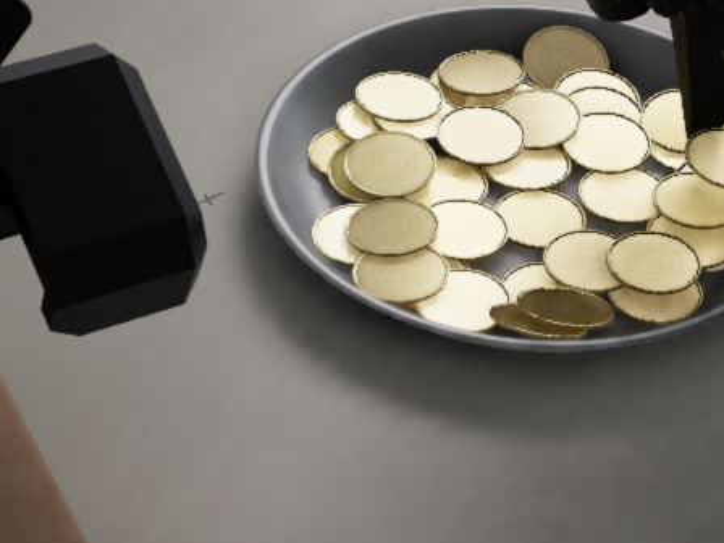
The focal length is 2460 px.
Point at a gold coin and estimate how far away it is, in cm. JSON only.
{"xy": [380, 238], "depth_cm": 86.3}
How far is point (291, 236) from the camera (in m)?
0.84
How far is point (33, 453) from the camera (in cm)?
63.4
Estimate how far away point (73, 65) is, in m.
0.56
